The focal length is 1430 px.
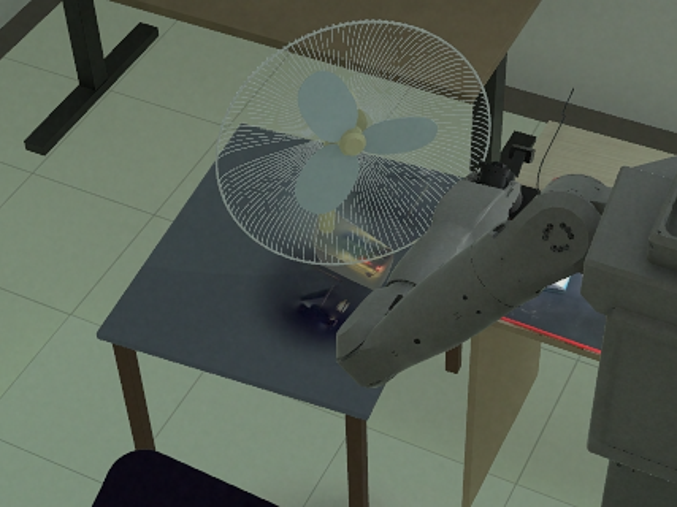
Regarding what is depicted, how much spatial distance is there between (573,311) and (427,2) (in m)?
1.115

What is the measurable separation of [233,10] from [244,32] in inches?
3.54

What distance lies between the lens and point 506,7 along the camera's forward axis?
11.319 feet

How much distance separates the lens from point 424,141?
279.3 cm

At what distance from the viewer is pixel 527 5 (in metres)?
3.452

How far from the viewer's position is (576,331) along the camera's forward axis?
2.615 m

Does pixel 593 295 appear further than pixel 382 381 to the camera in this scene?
No

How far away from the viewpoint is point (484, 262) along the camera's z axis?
2016mm

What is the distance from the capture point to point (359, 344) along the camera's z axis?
2.208m

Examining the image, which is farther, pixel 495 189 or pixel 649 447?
pixel 495 189

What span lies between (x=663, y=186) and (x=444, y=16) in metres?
1.766

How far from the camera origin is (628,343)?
5.701 feet

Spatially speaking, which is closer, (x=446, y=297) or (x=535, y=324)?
(x=446, y=297)

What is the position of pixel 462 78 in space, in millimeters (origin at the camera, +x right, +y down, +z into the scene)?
(283, -400, 3263)

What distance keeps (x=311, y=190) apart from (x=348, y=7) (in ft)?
2.730

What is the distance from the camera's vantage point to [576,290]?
2.687 metres

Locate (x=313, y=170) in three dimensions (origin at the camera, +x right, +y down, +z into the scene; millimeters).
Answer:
(-49, -162, 2773)
